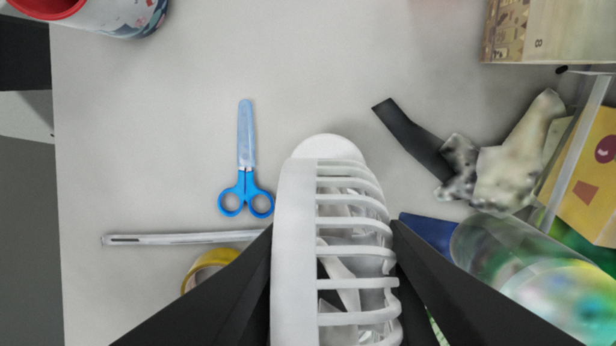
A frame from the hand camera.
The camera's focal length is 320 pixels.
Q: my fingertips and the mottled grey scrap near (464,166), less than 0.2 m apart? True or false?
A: false
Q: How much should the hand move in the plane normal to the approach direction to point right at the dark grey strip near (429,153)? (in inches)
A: right 4.0 in; down 2.7 in
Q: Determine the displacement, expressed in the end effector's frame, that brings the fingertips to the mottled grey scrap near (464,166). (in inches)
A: right 5.3 in; down 3.0 in; forward 7.5 in
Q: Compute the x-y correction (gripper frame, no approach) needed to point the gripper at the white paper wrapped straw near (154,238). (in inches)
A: left 7.5 in; down 6.6 in
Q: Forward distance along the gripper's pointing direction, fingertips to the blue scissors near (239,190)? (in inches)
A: 7.3 in
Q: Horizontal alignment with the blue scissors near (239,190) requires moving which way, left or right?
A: left
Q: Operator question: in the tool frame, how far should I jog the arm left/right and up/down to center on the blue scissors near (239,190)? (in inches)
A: left 3.6 in; down 4.4 in
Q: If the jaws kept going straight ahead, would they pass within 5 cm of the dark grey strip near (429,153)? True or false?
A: false
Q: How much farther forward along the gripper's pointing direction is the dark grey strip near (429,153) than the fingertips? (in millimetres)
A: 199 mm
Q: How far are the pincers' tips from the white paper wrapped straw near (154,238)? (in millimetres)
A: 302 mm
